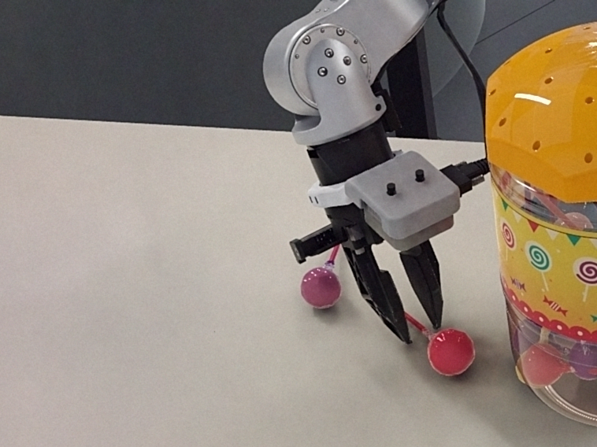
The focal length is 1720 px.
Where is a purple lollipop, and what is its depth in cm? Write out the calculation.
Position in the image: (326, 283)
Endpoints: (303, 276), (337, 276)
Size in pixels = 337 - 303 = 34 px
Real size: about 2.3 cm
Depth = focal length * real size / size in pixels = 1720 * 2.3 / 34 = 116.4 cm
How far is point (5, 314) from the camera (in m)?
1.172
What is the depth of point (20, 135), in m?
1.347
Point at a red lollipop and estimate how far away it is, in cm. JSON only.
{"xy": [448, 349], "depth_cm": 105.3}
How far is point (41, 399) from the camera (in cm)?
109.9
